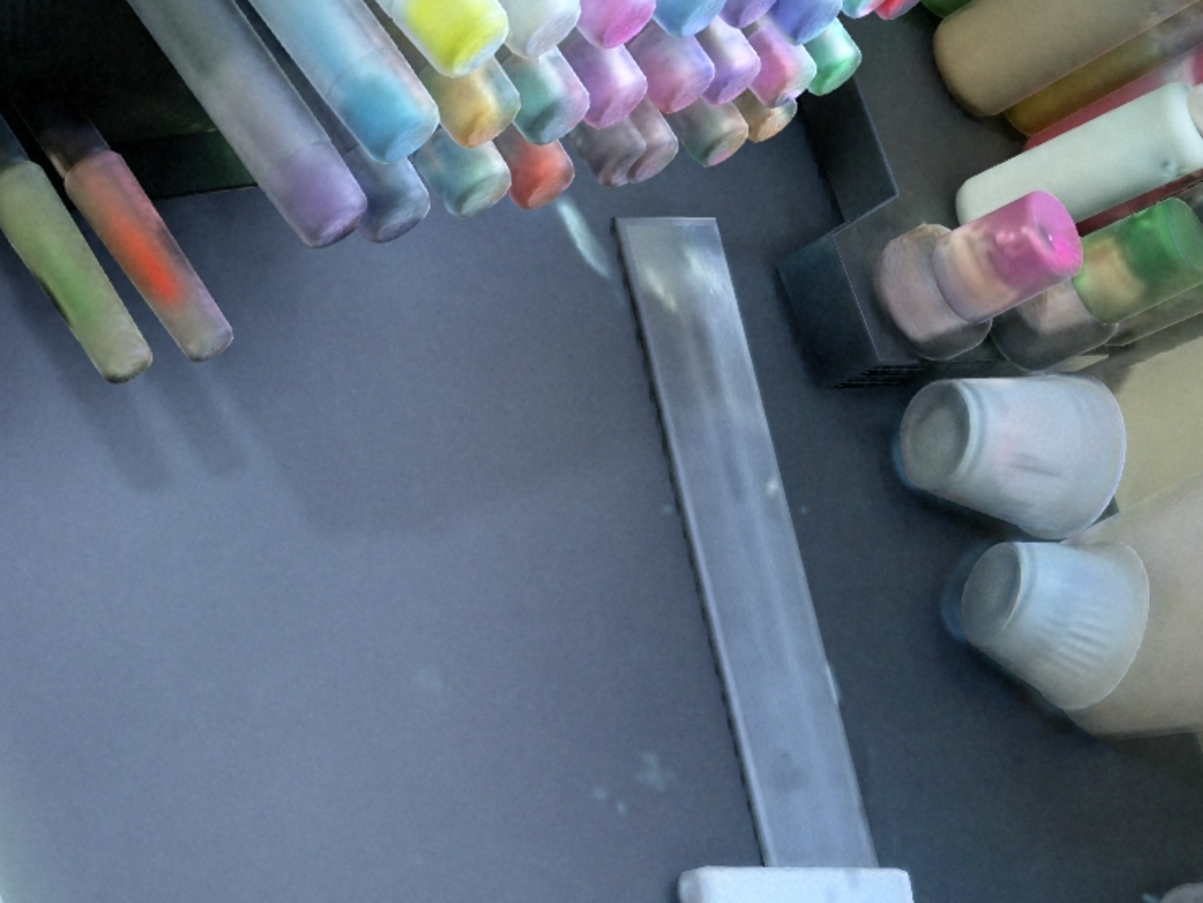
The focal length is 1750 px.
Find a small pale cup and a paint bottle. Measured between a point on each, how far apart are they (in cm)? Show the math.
Small pale cup: at (1069, 645), depth: about 49.1 cm
Paint bottle: at (966, 288), depth: about 48.3 cm
Gap in the image plane: about 10.3 cm
Depth gap = 49.1 - 48.3 = 0.8 cm
Straight-line distance = sqrt(gap in the image plane^2 + depth gap^2) = sqrt(10.3^2 + 0.8^2) = 10.3 cm
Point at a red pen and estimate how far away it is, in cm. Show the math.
Position in the image: (75, 155)
Opposite edges: (32, 79), (212, 358)
Size in the image = sqrt((212 - 32)^2 + (358 - 79)^2) = 332 px
True size: about 5.9 cm
Depth = focal length * true size / size in the image = 1750 * 5.9 / 332 = 31.1 cm
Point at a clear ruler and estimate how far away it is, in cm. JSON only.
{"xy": [796, 747], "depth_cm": 44.2}
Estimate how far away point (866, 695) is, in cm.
47.3
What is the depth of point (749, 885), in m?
0.40
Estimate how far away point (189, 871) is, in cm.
31.7
